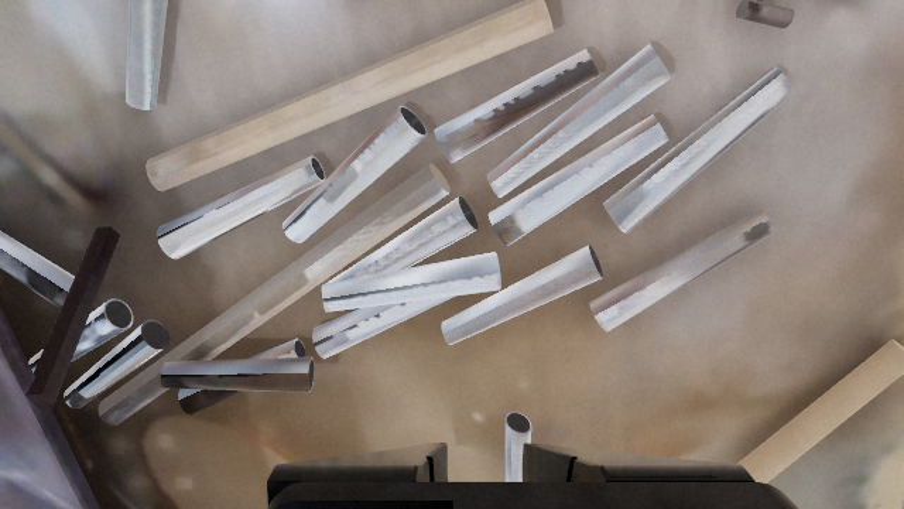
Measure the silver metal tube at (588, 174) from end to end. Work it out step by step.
Actual size ≈ 4.0 cm
Endpoints: (494, 231), (663, 130)
Size in pixels = √((663 − 494)² + (231 − 130)²) = 197 px
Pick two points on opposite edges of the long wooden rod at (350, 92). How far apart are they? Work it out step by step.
Actual size ≈ 8.8 cm
Endpoints: (148, 176), (547, 12)
Size in pixels = √((547 − 148)² + (176 − 12)²) = 431 px
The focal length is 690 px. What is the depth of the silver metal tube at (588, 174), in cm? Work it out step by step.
Depth = focal length × actual size / size in pixels = 690 × 4.0 / 197 = 14.0 cm
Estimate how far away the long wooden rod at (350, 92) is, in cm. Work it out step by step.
Depth = focal length × actual size / size in pixels = 690 × 8.8 / 431 = 14.1 cm
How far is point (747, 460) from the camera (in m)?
0.178
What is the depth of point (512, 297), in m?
0.157
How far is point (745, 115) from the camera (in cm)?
13.4
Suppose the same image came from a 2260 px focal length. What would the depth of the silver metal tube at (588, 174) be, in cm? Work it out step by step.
Depth = focal length × actual size / size in pixels = 2260 × 4.0 / 197 = 45.9 cm
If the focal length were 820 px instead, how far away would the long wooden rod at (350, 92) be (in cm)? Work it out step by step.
Depth = focal length × actual size / size in pixels = 820 × 8.8 / 431 = 16.7 cm
